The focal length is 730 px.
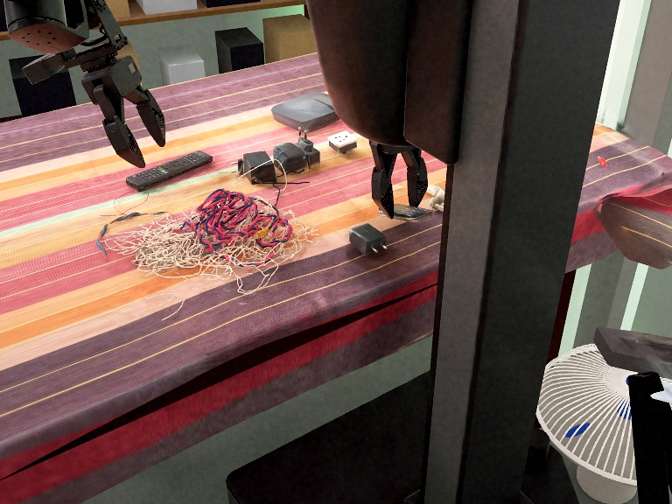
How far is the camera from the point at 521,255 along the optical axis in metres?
0.881

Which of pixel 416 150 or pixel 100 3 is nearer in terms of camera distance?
pixel 100 3

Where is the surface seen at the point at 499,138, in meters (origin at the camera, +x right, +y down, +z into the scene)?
(0.173, -0.120, 0.771)

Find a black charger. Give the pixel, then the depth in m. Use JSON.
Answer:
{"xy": [361, 239], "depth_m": 1.233}

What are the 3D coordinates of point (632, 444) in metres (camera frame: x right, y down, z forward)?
(0.628, 0.410, 1.535)

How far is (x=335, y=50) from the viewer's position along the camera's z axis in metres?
0.861

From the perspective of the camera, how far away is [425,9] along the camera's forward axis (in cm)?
78.1

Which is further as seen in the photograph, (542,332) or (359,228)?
(359,228)

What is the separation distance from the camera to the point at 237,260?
1182 mm

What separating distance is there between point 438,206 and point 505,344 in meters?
0.440

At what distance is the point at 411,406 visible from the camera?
5.085 feet

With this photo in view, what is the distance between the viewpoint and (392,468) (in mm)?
1417

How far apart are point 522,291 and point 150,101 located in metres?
0.703

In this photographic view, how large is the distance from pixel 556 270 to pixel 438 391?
9.68 inches

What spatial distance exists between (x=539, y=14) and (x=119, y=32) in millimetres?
701

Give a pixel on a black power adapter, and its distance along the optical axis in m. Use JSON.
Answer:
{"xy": [268, 169], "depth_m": 1.428}

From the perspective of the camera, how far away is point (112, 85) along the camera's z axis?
113.8cm

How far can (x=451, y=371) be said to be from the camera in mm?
998

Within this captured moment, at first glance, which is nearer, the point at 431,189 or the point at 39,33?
the point at 39,33
